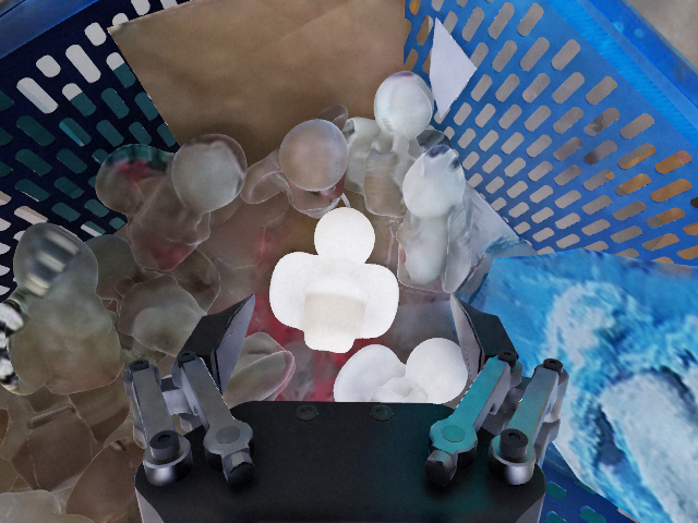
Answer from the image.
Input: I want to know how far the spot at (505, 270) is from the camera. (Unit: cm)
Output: 36.0 cm
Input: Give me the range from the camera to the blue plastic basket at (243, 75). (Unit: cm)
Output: 29.2 cm
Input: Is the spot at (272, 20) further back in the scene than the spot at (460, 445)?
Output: Yes
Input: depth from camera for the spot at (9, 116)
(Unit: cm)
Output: 25.0 cm
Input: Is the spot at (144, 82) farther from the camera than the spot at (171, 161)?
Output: No
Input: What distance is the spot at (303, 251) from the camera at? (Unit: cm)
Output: 39.5 cm
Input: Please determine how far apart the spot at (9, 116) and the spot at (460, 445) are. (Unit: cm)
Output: 26.9 cm
